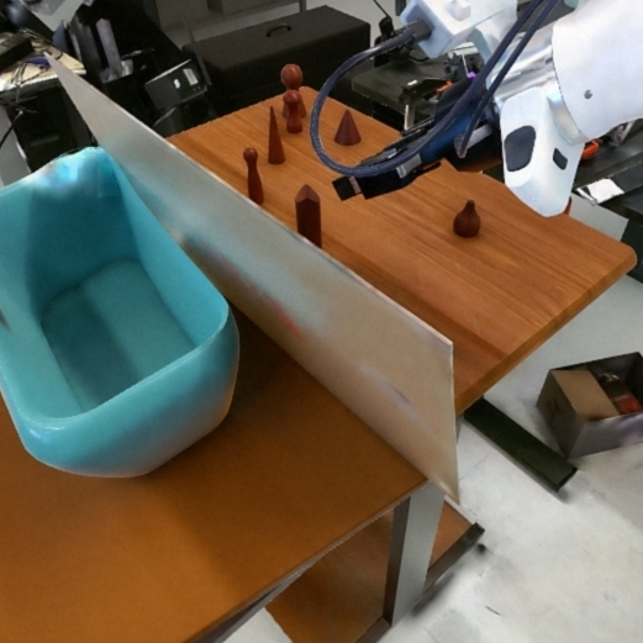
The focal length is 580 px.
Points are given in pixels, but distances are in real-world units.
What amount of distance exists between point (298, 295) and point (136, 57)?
5.124 feet

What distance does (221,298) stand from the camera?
574 mm

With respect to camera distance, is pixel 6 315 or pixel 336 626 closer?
pixel 6 315

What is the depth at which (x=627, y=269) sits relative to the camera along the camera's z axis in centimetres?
64.4

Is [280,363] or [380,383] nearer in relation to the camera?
[380,383]

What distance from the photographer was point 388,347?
0.43 metres

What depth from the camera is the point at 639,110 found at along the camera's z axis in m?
0.39

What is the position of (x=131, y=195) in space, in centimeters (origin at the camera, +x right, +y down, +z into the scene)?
(-23.5, -15.5, 73.9)

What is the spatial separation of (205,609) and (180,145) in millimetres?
613

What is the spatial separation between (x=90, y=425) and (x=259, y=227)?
8.29 inches

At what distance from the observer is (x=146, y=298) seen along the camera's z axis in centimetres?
82.7

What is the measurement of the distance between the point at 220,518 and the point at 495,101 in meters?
0.46

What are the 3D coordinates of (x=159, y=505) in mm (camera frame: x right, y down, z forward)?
(-167, 191, 604)

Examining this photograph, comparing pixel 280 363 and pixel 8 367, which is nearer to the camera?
pixel 8 367

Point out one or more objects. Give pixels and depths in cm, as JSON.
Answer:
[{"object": "brown board", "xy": [367, 369], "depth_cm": 50.6}, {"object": "open box", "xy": [580, 407], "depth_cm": 123.7}, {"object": "teal tub", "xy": [49, 305], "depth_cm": 82.5}]

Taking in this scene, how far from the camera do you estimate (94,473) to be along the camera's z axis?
0.53 m

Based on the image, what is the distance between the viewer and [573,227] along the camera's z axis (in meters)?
0.69

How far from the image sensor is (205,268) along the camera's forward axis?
2.581ft
